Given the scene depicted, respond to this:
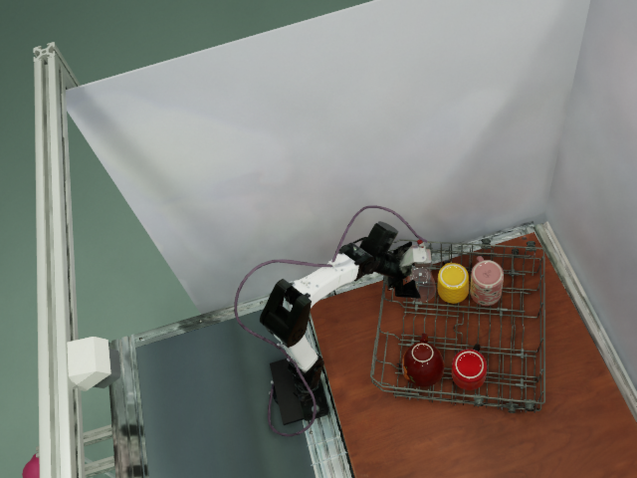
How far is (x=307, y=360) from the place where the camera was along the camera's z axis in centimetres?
171.4

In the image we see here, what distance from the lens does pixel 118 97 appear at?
132.6 cm

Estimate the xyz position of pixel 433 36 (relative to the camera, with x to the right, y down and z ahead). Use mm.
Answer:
(233, -410, 1387)

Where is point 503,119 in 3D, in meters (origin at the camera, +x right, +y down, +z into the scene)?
(0.446, -0.287, 1.656)

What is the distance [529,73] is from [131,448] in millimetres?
1397

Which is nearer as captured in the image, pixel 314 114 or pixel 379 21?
pixel 379 21

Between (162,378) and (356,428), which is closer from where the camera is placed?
(356,428)

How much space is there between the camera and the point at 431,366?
175.5 centimetres

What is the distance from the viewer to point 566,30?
57.54 inches

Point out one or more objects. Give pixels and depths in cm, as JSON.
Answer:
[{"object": "grey wire dish rack", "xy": [477, 401], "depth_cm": 168.1}, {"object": "pink patterned cup", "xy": [493, 273], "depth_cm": 182.8}, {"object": "yellow cup", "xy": [452, 279], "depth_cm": 187.2}, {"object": "red cup", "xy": [467, 364], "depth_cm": 173.2}]

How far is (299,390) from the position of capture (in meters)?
1.851

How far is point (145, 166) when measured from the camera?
149.8cm

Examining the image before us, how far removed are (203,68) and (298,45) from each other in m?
0.188

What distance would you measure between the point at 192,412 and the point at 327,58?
1056 mm

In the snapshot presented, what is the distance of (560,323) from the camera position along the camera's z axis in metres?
1.856

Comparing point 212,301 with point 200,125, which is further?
point 212,301

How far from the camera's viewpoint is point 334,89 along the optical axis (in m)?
1.442

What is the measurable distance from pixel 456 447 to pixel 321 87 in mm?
953
